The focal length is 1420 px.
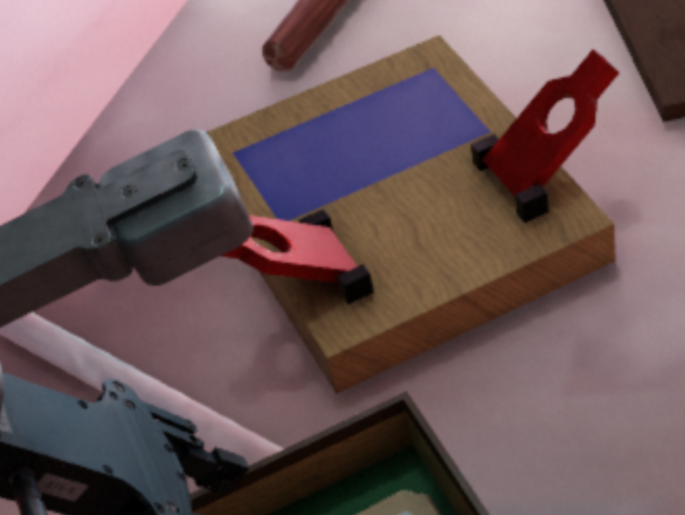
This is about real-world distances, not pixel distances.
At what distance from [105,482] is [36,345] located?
37.3 cm

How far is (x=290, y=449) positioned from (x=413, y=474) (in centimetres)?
6.7

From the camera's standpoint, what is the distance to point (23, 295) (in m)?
0.48

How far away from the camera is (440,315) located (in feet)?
2.81

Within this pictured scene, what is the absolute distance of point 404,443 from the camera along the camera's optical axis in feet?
2.35

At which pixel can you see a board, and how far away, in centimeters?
[442, 219], 90.3 centimeters

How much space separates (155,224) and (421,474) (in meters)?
0.28

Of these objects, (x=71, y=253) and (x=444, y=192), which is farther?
(x=444, y=192)

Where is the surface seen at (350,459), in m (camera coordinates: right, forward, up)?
(0.004, 0.705, -0.101)

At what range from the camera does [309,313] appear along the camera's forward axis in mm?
865

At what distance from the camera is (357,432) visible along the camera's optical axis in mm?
694

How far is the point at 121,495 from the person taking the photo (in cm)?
55.5

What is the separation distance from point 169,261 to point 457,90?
53.6 cm

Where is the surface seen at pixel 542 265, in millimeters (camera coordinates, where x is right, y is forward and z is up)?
(123, 870, -5)

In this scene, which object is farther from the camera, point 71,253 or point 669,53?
point 669,53

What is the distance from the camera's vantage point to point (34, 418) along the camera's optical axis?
1.784 feet

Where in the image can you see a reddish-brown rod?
(277,46)

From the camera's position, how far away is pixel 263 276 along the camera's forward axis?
935 mm

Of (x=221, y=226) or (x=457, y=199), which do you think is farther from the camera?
(x=457, y=199)
